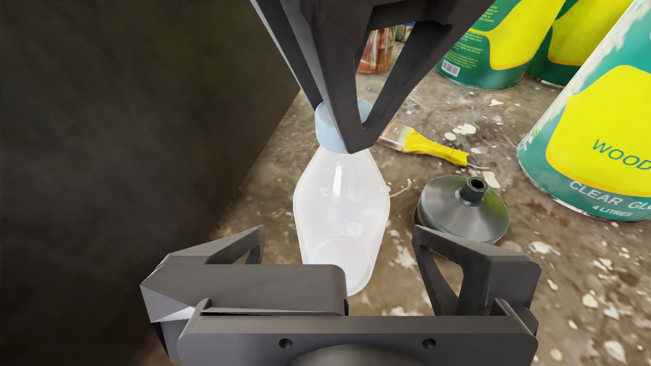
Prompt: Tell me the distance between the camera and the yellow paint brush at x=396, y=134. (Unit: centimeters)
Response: Roughly 39.1 cm from the viewpoint.

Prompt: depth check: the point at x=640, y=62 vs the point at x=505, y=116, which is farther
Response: I think the point at x=505, y=116.

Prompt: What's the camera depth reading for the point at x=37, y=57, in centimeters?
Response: The depth is 11.5 cm.

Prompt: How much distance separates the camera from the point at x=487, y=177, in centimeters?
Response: Roughly 35.4 cm from the viewpoint.

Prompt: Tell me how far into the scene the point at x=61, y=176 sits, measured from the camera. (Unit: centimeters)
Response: About 13.3 cm.

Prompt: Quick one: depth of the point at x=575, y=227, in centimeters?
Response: 30.2 cm or so.

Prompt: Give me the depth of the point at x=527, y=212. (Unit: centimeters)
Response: Roughly 31.6 cm.

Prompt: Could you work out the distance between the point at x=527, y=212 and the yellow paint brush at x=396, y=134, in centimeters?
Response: About 18.7 cm, straight-line.

